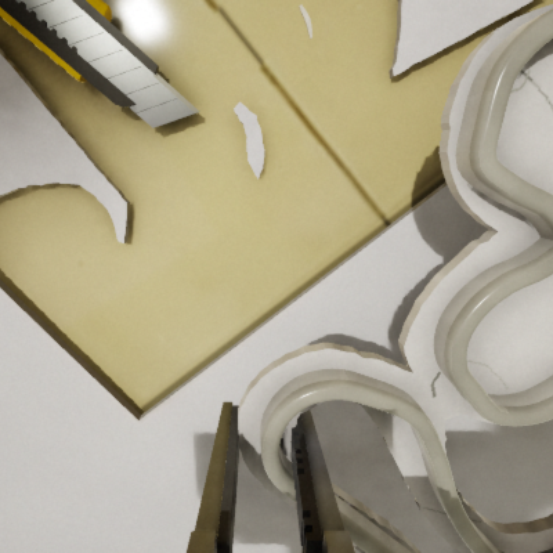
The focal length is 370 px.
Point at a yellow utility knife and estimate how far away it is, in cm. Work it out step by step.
Location: (91, 33)
Endpoints: (73, 75), (114, 26)
Apparent size = sqrt((114 - 73)**2 + (75 - 26)**2) = 64 px
Real size ~ 2.5 cm
Depth = focal length * real size / apparent size = 370 * 2.5 / 64 = 14.5 cm
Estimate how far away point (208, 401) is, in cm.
19.2
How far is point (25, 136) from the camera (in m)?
0.16
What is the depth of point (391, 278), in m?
0.18
